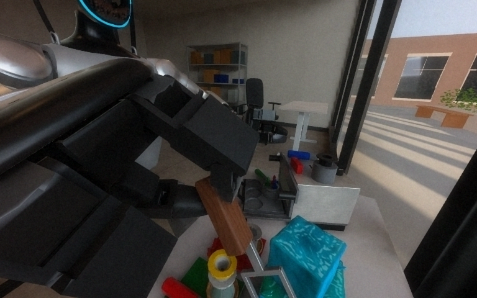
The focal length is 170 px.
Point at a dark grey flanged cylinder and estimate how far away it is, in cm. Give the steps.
Position in the image: (322, 166)
Edge pixels: (320, 183), (328, 154)
Size in pixels = √((328 − 320)² + (183 − 154)²) = 30 px
Physical size ≈ 6.4 cm
Depth = focal length × physical size ÷ size in pixels = 170 × 6.4 ÷ 30 = 36.3 cm
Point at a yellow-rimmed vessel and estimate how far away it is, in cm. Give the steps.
Position in the image: (227, 267)
Edge pixels: (209, 257), (233, 273)
Size in pixels = √((233 − 209)² + (273 − 257)²) = 29 px
Physical size ≈ 3.9 cm
Depth = focal length × physical size ÷ size in pixels = 170 × 3.9 ÷ 29 = 22.9 cm
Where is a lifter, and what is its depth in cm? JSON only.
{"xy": [232, 223], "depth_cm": 11.9}
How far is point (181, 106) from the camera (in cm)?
8.5
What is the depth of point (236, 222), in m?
0.122
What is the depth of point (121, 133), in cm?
6.3
